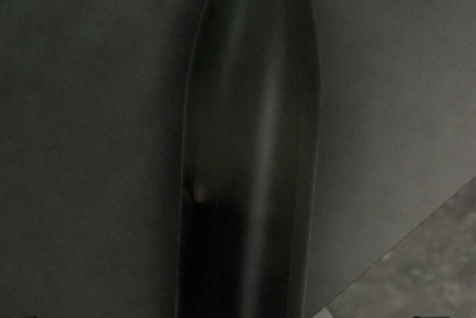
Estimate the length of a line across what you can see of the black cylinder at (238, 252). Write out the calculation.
Physical size ≈ 3.7 cm
Endpoints: (178, 248), (307, 257)
Size in pixels = √((307 − 178)² + (257 − 248)²) = 129 px
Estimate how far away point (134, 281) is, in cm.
20.6
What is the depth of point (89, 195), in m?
0.201
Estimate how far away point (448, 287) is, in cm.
114.5
